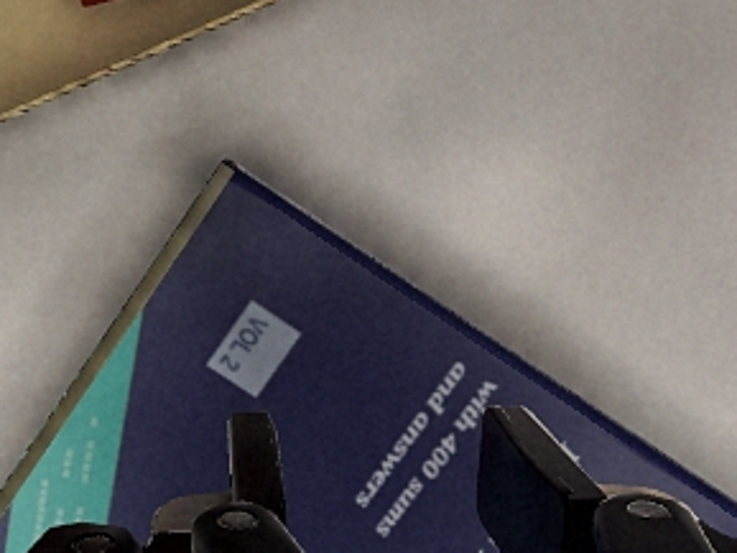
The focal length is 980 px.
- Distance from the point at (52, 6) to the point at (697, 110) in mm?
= 186
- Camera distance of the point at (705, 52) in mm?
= 312
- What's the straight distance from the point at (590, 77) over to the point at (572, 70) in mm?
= 6
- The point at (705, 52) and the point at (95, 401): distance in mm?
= 198
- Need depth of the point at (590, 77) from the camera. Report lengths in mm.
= 306
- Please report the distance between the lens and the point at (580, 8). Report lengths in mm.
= 304
